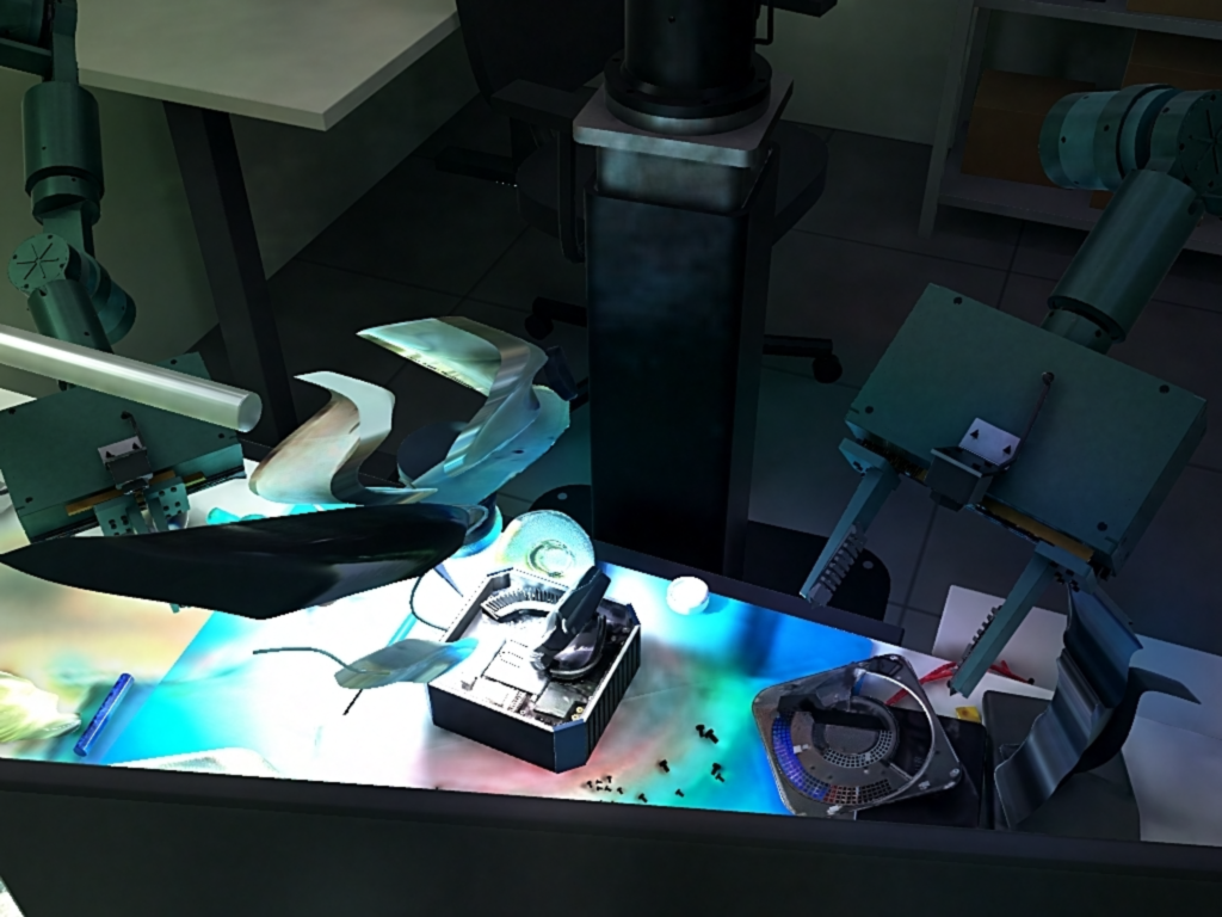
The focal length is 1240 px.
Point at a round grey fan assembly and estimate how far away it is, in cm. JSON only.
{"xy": [850, 727], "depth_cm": 83.1}
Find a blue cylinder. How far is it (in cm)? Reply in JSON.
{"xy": [118, 689], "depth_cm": 87.2}
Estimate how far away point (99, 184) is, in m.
1.022
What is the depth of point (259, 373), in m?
2.124
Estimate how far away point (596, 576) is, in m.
0.861
